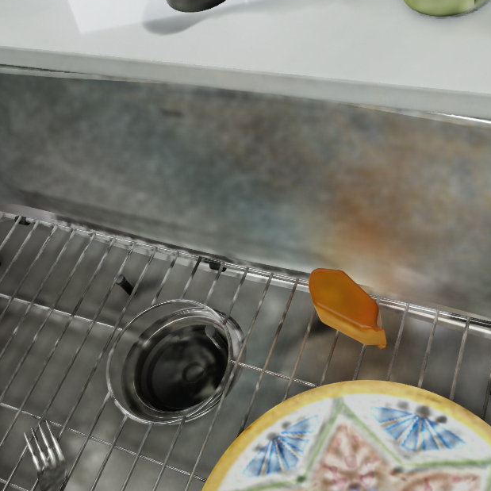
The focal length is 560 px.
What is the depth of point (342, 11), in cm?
36.8
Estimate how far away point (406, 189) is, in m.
0.403
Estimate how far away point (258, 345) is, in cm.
53.4
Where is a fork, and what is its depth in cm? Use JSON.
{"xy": [55, 477], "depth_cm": 46.8}
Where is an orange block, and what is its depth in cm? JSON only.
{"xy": [344, 305], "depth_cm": 44.9}
